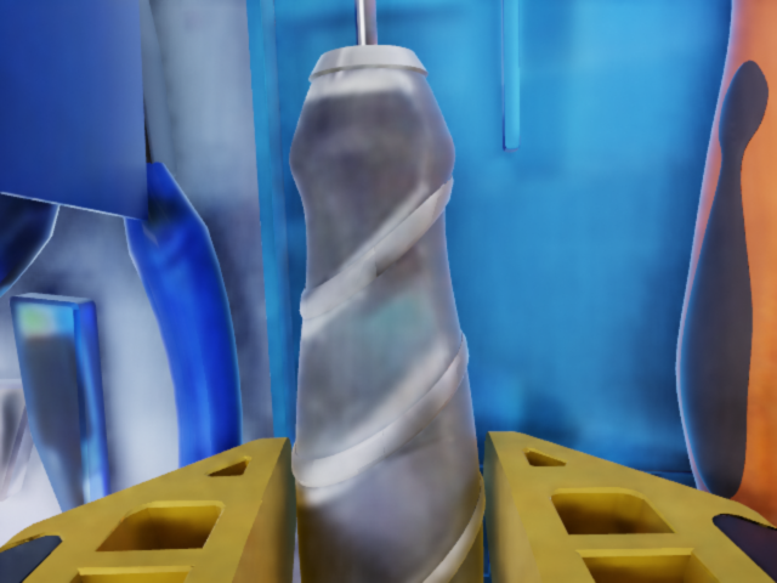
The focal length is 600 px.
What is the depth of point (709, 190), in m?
0.083
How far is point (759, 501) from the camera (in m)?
0.076
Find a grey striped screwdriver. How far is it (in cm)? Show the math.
Location: (378, 347)
Endpoints: (301, 300), (452, 288)
Size in pixels = sqrt((452 - 301)^2 + (300 - 288)^2) = 151 px
Real size: about 1.9 cm
Distance from the camera = focal length * real size / size in pixels = 600 * 1.9 / 151 = 7.5 cm
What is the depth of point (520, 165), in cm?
10.2
